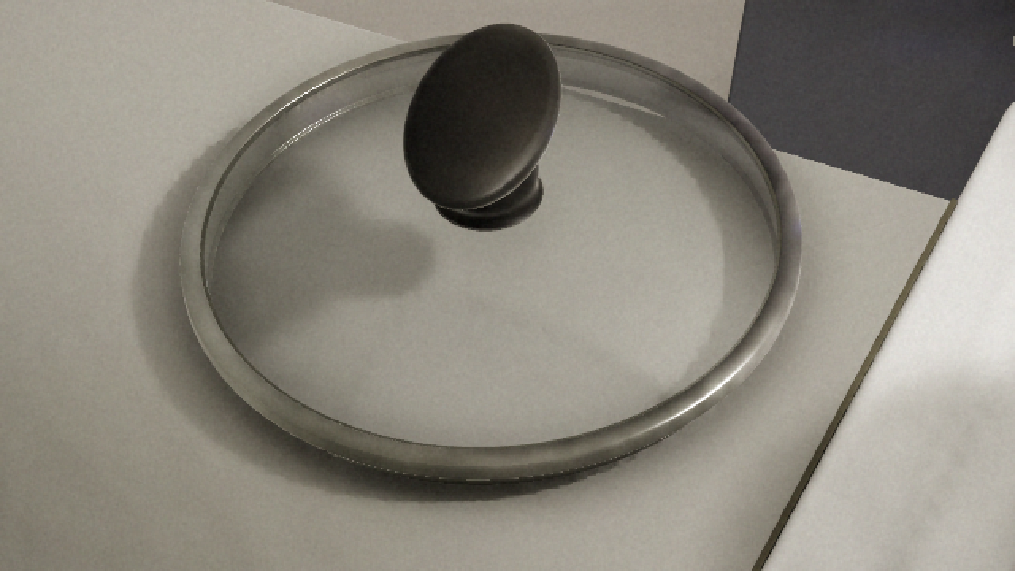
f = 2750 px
Query: Tell me the distance from the camera to the glass lid.
Result: ~671 mm
Query: Looking at the picture, what's the actual width of the glass lid?
Result: ~154 mm
